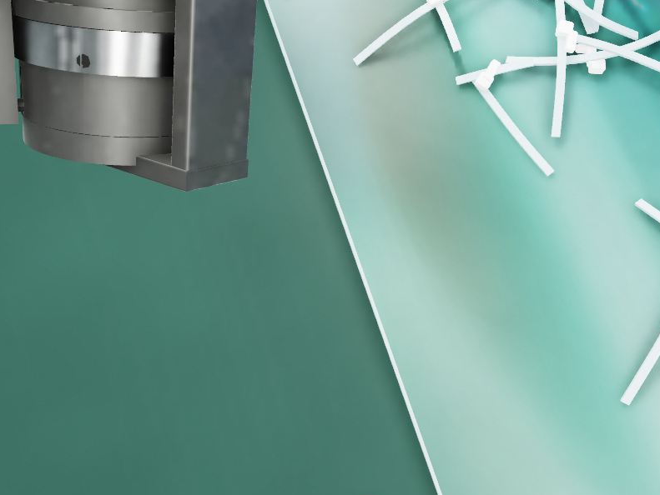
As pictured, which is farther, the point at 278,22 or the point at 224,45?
the point at 278,22

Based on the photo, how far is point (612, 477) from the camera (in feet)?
1.359

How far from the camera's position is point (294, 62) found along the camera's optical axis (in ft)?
1.671

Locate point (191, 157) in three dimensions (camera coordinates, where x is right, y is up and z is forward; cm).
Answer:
(-4.2, 2.8, 23.9)

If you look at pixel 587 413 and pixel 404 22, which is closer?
pixel 587 413

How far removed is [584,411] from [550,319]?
0.053 metres

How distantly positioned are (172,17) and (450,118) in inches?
10.70

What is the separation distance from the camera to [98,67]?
23.5 cm

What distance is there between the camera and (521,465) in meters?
0.423

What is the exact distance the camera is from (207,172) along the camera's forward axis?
24.6 cm

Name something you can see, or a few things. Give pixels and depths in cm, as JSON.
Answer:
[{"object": "white connector", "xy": [564, 31], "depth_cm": 46.3}]

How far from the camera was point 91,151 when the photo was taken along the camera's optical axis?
0.808ft

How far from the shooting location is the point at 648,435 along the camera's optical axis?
0.416 metres

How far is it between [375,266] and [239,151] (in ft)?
0.729

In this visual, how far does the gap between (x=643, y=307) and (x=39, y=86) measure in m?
0.334

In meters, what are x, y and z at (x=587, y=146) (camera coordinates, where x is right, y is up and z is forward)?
(0.150, 0.059, 0.462)

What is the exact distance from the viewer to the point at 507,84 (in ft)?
1.575
